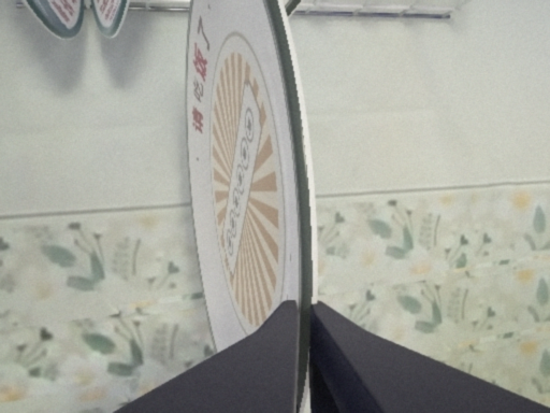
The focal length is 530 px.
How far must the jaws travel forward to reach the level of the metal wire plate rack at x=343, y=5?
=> 10.8in
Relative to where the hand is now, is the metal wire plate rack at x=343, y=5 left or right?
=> right
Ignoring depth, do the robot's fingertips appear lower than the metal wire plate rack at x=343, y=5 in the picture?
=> yes
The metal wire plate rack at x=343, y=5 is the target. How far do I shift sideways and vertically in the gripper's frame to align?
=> right 1.6in / up 2.8in
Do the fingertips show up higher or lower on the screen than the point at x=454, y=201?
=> lower
